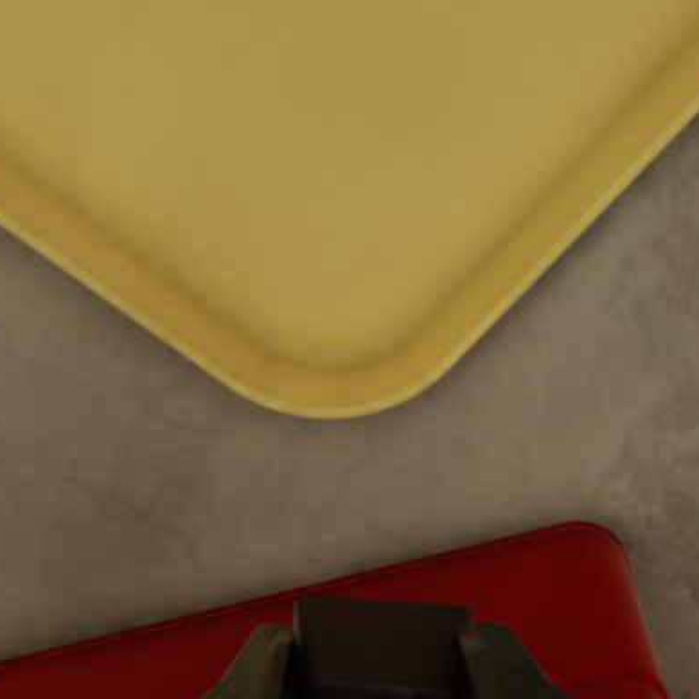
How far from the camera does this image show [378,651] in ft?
0.577

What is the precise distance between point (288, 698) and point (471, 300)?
12.3cm

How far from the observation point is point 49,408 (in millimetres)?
295

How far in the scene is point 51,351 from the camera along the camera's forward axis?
0.948 feet

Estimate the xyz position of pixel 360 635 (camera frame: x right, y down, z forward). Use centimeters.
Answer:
(0.2, 4.1, 17.8)

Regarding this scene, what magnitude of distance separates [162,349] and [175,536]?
2.03 inches

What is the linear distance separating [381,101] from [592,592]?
118mm

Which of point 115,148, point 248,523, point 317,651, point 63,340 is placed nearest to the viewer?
point 317,651

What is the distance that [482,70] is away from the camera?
25.4 centimetres

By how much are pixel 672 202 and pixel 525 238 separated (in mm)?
35

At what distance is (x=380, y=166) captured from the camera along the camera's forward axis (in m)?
0.263

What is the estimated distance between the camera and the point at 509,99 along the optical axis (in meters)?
0.257

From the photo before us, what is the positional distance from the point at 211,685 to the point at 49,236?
0.111 metres

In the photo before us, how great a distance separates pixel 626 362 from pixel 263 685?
0.508 ft

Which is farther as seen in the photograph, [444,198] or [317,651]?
[444,198]

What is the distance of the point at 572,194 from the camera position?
0.258m

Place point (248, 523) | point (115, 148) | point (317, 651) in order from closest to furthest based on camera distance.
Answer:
point (317, 651)
point (115, 148)
point (248, 523)

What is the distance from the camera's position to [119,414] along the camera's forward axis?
29.6 cm

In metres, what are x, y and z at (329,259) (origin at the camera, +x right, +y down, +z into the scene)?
(-0.004, -0.020, 0.273)

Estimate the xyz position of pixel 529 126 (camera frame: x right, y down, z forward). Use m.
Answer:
(0.038, -0.047, 0.259)

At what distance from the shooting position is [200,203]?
26.8cm

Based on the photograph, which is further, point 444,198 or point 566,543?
point 566,543
